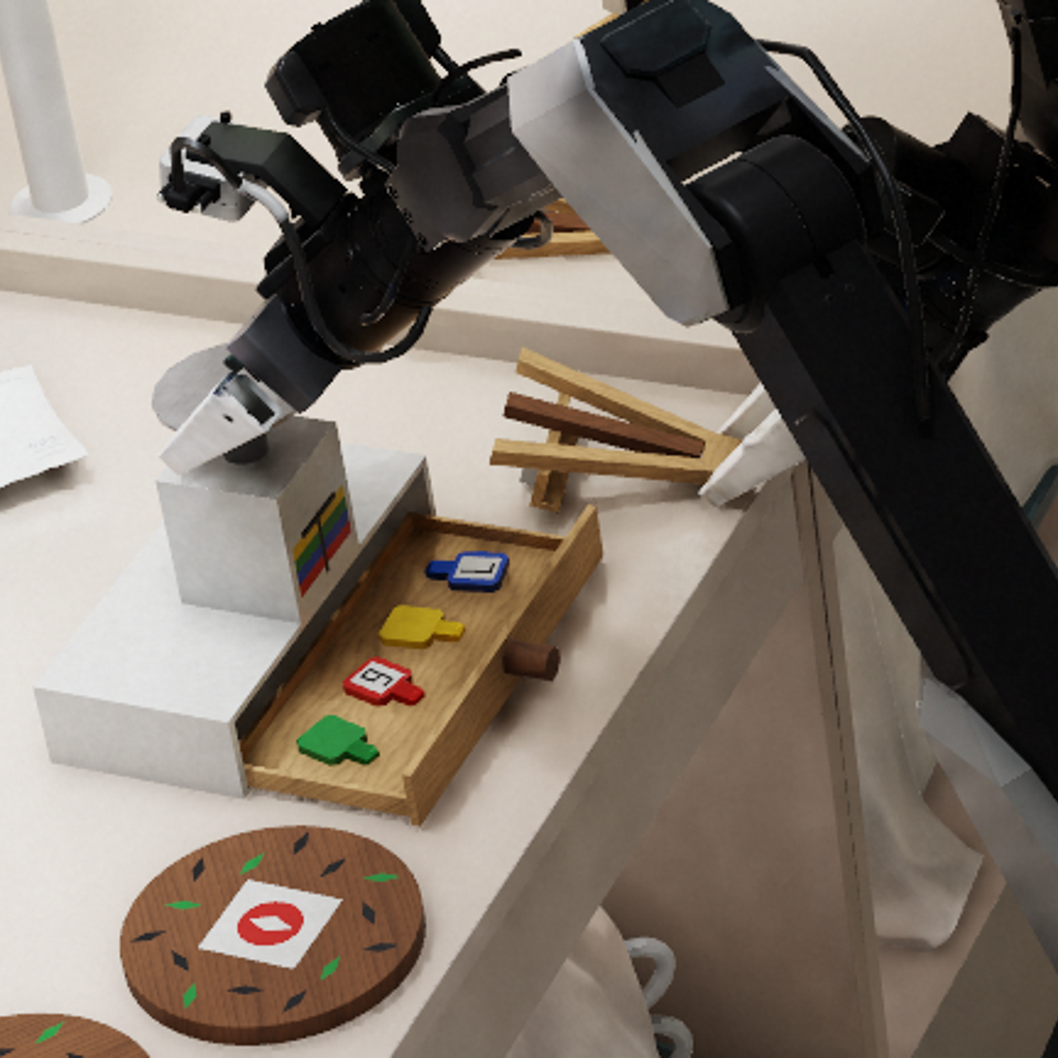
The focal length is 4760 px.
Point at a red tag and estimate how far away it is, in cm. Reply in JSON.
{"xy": [383, 677], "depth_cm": 223.9}
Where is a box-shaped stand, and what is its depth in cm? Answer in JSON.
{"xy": [224, 679], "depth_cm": 219.9}
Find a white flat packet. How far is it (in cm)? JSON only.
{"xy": [25, 442], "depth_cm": 243.9}
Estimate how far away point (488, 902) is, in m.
2.11
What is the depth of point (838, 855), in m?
2.56
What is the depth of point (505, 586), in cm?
229.0
